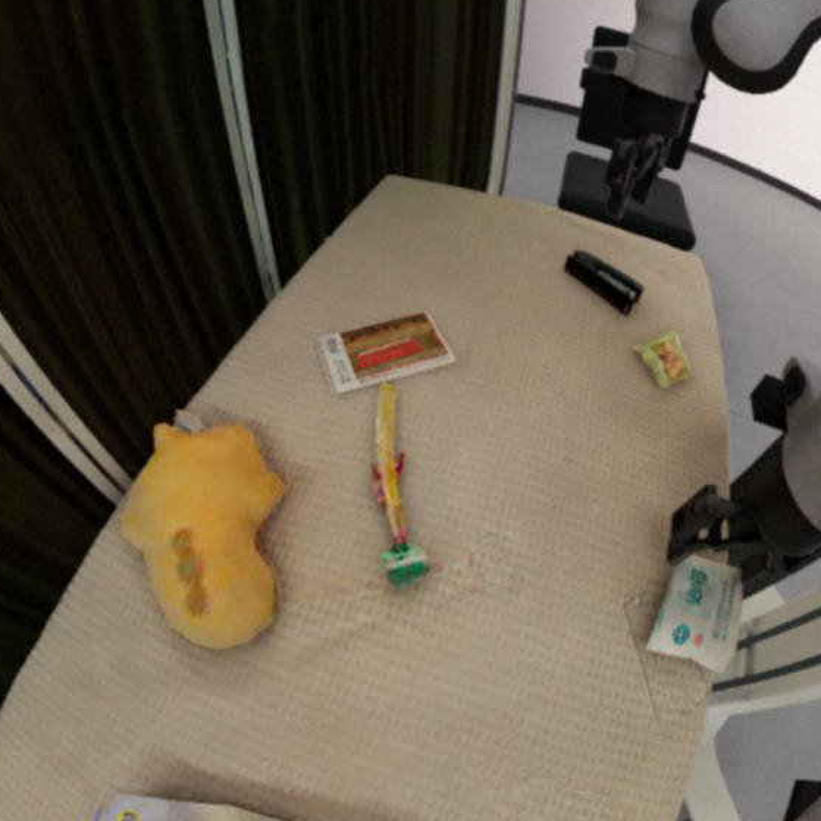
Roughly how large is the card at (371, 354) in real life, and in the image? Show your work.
Actual span ≈ 13.8 cm
Opposite edges: (329, 365), (442, 336)
Apparent span = sqrt((442 - 329)^2 + (365 - 336)^2) = 117 px
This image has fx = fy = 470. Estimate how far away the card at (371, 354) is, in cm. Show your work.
Distance = focal length * actual span / apparent span = 470 * 13.8 / 117 = 55.4 cm
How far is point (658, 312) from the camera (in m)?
0.583
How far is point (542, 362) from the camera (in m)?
0.528
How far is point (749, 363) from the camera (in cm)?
141.8
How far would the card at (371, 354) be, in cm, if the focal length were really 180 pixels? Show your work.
Distance = focal length * actual span / apparent span = 180 * 13.8 / 117 = 21.2 cm
